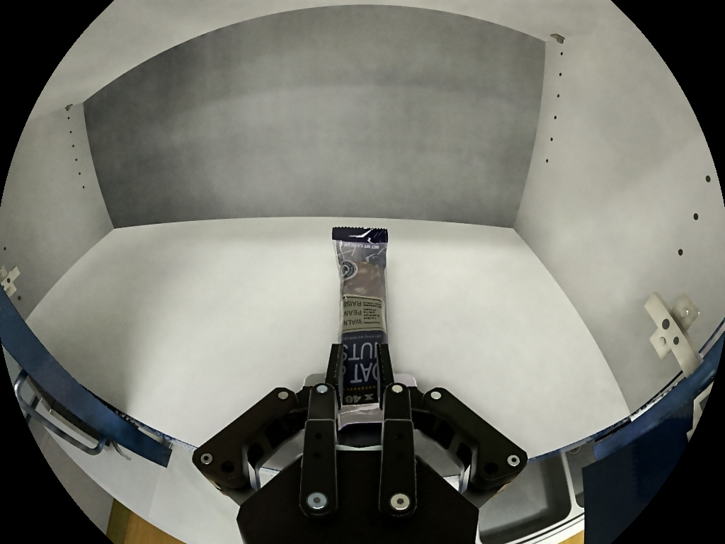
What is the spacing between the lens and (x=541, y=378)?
0.16 m

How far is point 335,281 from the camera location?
10.05 inches

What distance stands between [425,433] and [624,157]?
289 millimetres

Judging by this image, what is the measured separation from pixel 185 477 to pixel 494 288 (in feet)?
3.18

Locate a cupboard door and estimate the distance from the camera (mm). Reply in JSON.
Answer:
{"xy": [155, 448], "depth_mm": 134}

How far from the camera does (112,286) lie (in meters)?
0.23

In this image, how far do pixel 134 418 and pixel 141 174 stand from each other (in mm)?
427

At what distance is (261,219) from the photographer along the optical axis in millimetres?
374

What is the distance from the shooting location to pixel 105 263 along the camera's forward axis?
0.28 m

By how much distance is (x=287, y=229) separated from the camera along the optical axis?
34.6 centimetres

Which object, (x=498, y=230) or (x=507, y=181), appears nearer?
(x=507, y=181)

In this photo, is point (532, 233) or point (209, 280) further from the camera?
point (532, 233)

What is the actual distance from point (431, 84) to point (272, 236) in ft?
0.96

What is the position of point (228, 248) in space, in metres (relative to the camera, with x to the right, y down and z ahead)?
(-0.179, -0.032, 0.306)

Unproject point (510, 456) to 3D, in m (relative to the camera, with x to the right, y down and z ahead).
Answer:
(0.056, 0.070, 0.067)

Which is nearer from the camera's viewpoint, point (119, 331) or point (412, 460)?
point (412, 460)

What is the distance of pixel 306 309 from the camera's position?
0.733ft

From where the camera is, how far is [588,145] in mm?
177
